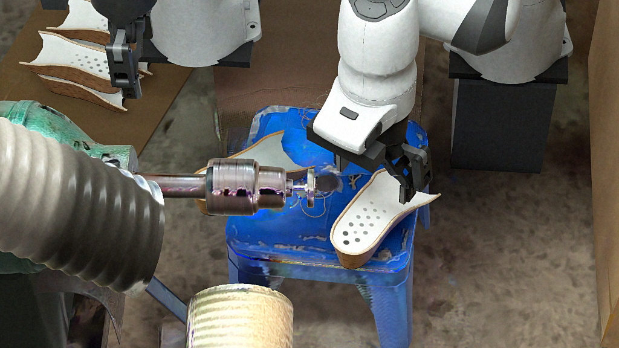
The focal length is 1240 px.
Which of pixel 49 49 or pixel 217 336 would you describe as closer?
pixel 217 336

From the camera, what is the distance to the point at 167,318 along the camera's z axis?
1708 millimetres

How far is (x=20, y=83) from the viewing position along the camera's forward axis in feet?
6.83

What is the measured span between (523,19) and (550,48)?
0.306 ft

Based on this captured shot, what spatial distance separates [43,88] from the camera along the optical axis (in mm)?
2074

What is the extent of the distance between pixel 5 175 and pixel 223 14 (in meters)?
0.81

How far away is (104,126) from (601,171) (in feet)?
2.59

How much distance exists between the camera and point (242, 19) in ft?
5.94

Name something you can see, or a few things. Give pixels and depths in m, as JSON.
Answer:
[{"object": "shiny metal disc", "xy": [311, 194], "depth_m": 1.207}, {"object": "ribbed hose", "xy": [50, 200], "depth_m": 1.037}]

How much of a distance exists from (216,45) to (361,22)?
0.56 m

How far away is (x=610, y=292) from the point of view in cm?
170.4

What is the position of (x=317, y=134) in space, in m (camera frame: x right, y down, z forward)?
(0.009, -0.045, 1.403)

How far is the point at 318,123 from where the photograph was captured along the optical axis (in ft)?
4.51

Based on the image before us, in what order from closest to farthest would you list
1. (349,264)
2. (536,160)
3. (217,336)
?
(217,336) → (349,264) → (536,160)

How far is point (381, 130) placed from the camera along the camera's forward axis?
138.1 cm

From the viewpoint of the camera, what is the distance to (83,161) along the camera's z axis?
3.531ft

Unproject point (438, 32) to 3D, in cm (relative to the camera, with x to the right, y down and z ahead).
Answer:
(14.1, -15.5, 135.9)

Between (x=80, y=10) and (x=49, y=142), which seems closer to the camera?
(x=49, y=142)
